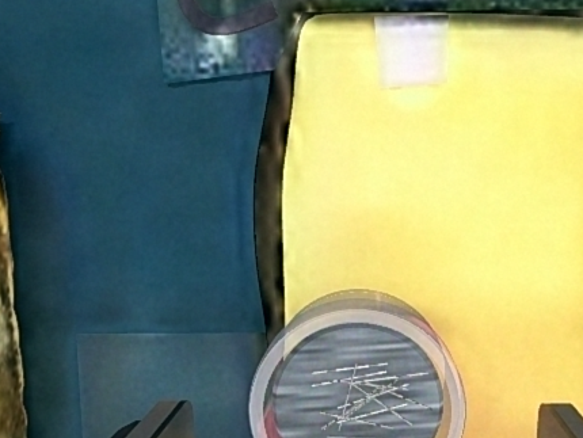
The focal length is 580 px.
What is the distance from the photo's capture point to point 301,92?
0.629ft

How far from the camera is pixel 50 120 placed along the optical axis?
20.6cm

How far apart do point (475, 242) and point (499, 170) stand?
0.03 metres

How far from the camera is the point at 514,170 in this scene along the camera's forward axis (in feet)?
0.61

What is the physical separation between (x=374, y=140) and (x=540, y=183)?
56 mm

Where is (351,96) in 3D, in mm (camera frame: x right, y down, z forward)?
(20, -39, 190)

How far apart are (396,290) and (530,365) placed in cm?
5.4

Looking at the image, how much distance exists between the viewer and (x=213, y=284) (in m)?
0.20

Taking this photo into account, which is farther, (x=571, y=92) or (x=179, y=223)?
(x=179, y=223)

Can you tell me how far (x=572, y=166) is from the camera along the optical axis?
0.598 feet

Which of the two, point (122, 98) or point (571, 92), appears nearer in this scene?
point (571, 92)

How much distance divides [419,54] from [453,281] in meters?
0.07

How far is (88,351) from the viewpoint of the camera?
21.2 centimetres

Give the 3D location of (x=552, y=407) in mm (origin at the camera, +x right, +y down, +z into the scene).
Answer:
(61, 44, 125)

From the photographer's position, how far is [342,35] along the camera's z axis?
0.619 feet

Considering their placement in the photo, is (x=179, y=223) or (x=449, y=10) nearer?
(x=449, y=10)

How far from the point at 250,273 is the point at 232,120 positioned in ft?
0.17

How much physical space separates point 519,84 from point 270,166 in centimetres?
8.4

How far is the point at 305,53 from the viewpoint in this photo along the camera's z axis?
0.19 metres

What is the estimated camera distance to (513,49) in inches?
7.17

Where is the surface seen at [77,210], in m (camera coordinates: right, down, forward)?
(-0.071, -0.002, 0.208)
